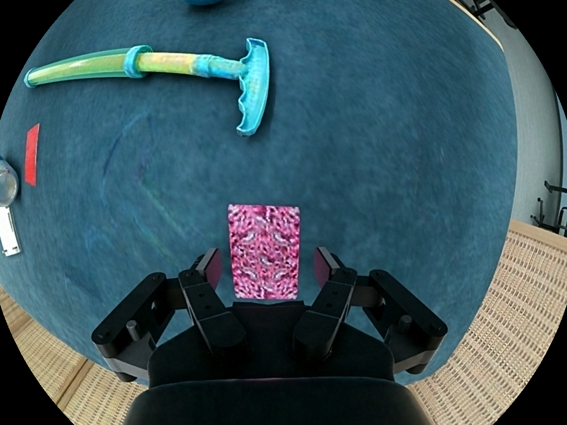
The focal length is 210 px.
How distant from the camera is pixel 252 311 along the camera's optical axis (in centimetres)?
7.6

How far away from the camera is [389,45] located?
5.42 inches

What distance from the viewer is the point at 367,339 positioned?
0.190 ft

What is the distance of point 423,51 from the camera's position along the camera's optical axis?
0.14 m

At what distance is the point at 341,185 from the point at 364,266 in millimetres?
81

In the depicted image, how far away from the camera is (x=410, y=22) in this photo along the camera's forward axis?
0.13 metres

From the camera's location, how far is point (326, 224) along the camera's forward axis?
16.9cm

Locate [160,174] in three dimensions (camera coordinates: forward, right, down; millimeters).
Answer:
(150, -103, -32)

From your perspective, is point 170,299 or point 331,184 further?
point 331,184

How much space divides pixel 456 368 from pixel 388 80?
54.0cm

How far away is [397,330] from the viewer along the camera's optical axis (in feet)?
0.21

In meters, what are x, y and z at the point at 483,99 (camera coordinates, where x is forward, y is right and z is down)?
(0.153, 0.275, -0.156)

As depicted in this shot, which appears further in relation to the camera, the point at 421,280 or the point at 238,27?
the point at 421,280

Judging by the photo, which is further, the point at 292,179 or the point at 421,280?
the point at 421,280

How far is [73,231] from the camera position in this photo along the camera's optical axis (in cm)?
15.0

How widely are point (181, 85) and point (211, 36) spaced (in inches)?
2.14

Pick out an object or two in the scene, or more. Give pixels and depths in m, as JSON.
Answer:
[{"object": "pink patterned card", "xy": [250, 228], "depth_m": 0.163}]

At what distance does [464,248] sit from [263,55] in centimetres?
31.0
